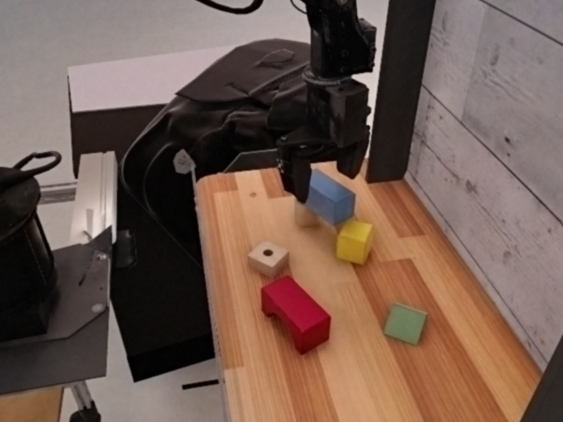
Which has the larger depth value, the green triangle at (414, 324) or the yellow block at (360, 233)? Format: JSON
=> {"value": "yellow block"}
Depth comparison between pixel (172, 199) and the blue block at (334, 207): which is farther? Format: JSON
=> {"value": "pixel (172, 199)"}
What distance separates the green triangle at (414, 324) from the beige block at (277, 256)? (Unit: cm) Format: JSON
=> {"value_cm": 14.1}
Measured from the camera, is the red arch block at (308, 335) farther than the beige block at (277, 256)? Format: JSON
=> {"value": false}
